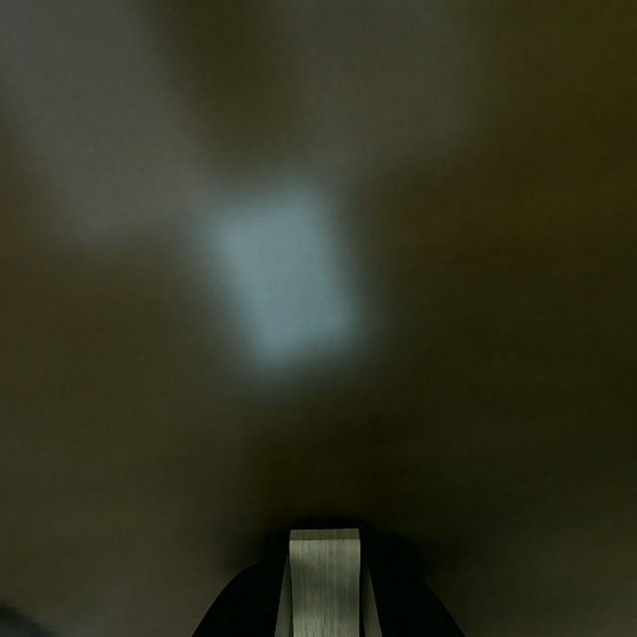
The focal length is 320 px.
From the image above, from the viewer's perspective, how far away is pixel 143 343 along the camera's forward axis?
2.99 inches

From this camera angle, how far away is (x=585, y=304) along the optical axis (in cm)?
7.3

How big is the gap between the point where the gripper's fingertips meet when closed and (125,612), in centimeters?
7.0

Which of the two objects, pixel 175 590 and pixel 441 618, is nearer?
pixel 441 618

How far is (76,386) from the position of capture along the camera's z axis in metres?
0.079

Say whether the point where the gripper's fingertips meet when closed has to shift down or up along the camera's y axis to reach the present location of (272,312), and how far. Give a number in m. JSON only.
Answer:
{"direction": "up", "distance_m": 0.076}

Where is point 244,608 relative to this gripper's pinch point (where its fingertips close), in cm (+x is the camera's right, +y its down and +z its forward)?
(-2.0, -0.5, -1.6)

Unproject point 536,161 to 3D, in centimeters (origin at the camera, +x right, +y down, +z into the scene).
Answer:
(4.3, -3.1, 6.4)

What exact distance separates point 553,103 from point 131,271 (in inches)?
3.57

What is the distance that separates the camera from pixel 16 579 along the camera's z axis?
10.0cm

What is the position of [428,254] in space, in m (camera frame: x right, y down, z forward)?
(0.024, -0.014, 0.070)

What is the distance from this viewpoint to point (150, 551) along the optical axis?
97 mm

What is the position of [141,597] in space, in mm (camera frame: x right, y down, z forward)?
(-56, 89, 103)

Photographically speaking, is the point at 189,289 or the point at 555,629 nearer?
the point at 189,289

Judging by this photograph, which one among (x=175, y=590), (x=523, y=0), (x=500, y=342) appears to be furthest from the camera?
(x=175, y=590)

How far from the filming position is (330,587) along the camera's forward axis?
90 millimetres

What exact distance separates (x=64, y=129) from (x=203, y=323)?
0.045 metres

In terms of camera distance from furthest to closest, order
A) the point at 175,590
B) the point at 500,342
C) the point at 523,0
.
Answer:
the point at 175,590
the point at 500,342
the point at 523,0

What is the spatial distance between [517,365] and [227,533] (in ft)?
0.302

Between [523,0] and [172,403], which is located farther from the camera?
[172,403]

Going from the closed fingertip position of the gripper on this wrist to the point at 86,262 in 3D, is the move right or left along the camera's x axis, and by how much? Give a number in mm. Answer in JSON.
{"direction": "left", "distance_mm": 52}

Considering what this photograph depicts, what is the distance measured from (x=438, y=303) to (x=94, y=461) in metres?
0.097

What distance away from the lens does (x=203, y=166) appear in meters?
0.064

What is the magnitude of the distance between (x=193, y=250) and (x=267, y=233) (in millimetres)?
16

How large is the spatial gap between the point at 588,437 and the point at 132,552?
0.133 m

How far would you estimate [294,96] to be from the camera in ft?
0.198

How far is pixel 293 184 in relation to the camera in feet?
0.214
